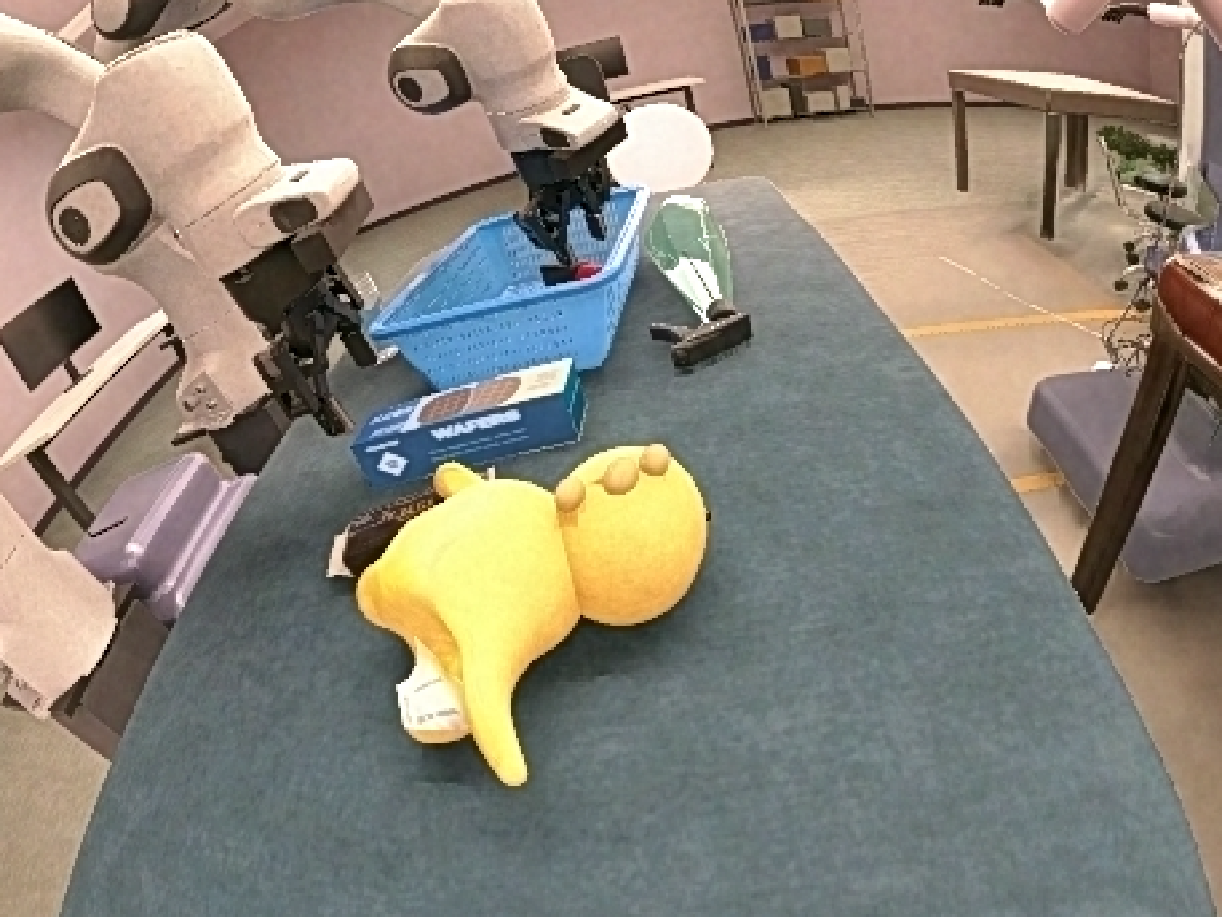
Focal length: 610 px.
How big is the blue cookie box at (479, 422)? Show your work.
Actual size ≈ 20.8 cm
Endpoints: (354, 454), (585, 396)
Size in the image = √((585 - 354)² + (454 - 396)²) = 238 px
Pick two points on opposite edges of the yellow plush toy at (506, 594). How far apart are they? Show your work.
Actual size ≈ 18.4 cm
Endpoints: (401, 718), (634, 446)
Size in the image = √((634 - 401)² + (718 - 446)²) = 358 px
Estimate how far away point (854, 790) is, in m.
0.24
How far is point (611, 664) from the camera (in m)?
0.33
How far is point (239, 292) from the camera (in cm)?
35.5
